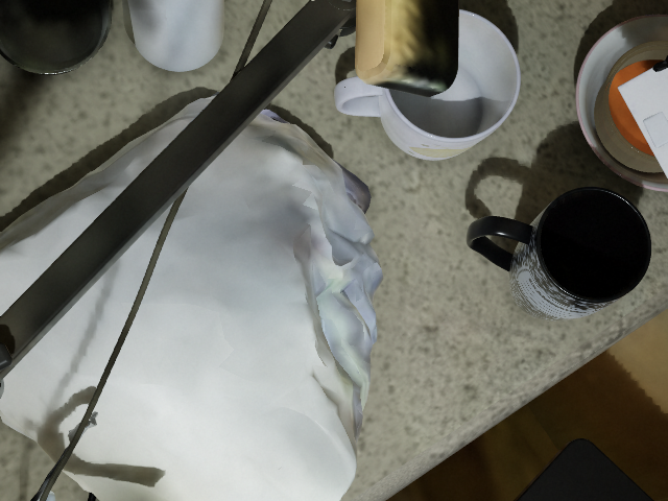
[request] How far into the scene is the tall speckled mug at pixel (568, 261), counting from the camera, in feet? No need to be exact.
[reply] 5
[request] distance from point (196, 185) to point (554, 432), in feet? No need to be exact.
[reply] 3
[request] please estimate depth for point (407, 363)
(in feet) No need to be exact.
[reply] 5
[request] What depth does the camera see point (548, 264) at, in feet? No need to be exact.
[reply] 5
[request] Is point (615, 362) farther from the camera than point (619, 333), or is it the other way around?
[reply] point (615, 362)
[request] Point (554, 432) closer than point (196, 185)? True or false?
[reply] false
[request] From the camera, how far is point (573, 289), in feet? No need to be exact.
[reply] 5
